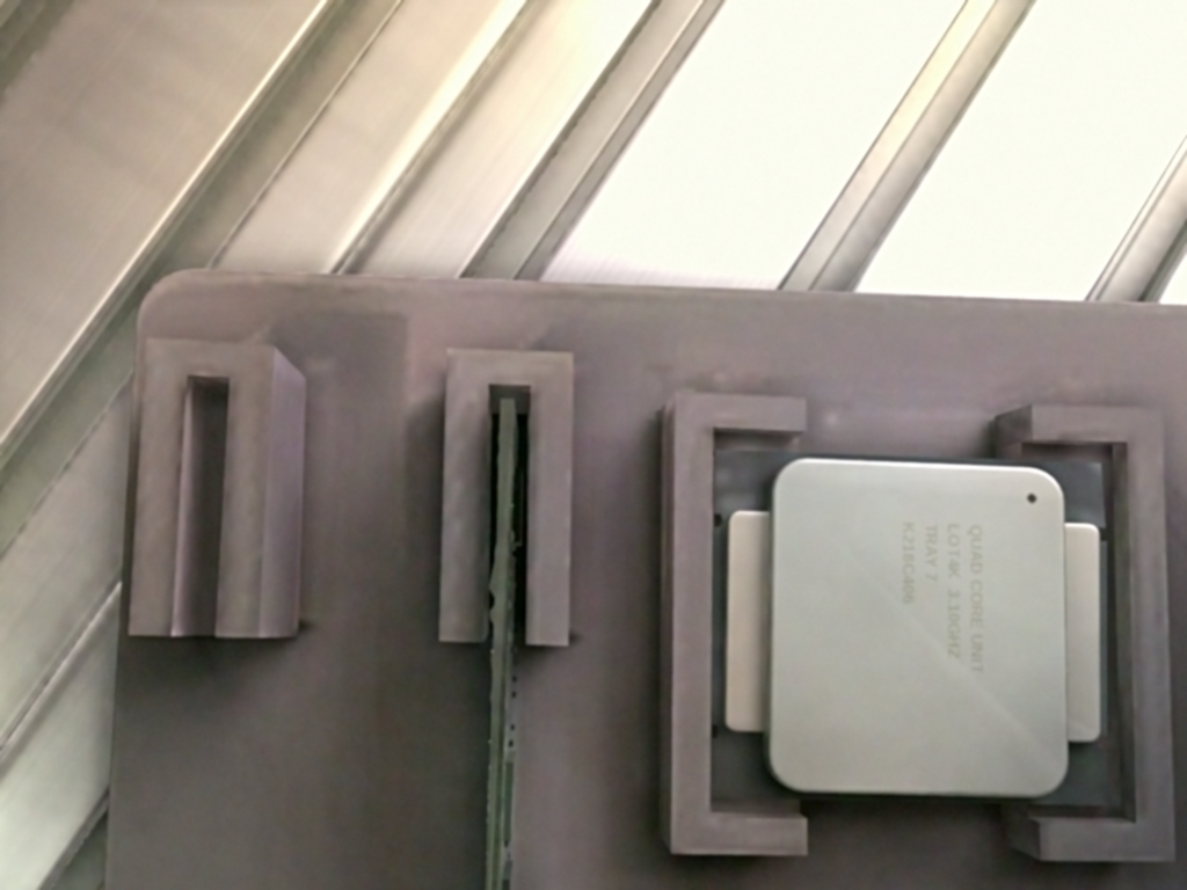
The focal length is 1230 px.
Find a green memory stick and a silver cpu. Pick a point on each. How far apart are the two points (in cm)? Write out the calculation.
Green memory stick: at (495, 881), depth ≈ 13.6 cm
Silver cpu: at (894, 582), depth ≈ 15.7 cm
Difference in the image plane ≈ 5.8 cm
Depth difference = 15.7 - 13.6 = 2.1 cm
Distance = √(difference in the image plane² + depth difference²) = √(5.8² + 2.1²) = 6.2 cm
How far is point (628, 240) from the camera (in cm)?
18.3
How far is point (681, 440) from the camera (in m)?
0.159
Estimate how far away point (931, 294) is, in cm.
17.7
